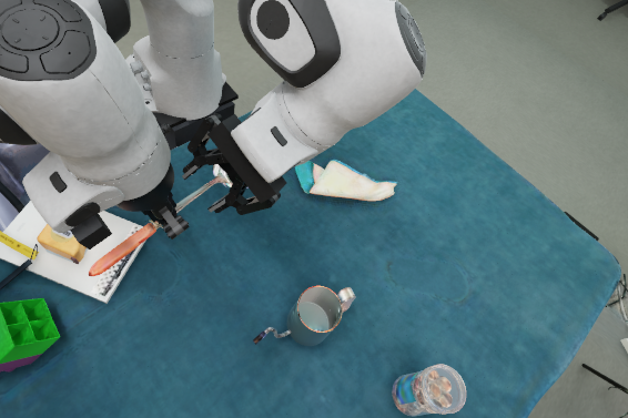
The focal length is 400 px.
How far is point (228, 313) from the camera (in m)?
0.607
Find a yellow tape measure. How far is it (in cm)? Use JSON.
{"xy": [24, 248], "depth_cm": 59.0}
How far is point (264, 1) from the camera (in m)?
0.344
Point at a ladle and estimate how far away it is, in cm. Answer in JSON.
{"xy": [119, 250], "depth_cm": 52.7}
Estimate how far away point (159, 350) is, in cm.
56.4
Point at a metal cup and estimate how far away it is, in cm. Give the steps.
Pixel: (315, 323)
Endpoints: (293, 306), (324, 339)
Span in the image = sqrt((324 - 293)^2 + (339 - 306)^2) = 45 px
Actual span ≈ 6.4 cm
Distance = focal length * actual span / span in the image = 400 * 6.4 / 45 = 56.9 cm
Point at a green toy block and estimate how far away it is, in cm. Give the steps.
Pixel: (8, 332)
Endpoints: (10, 301), (29, 356)
Span in the image = sqrt((29 - 10)^2 + (356 - 301)^2) = 58 px
Actual span ≈ 7.3 cm
Distance = focal length * actual span / span in the image = 400 * 7.3 / 58 = 50.3 cm
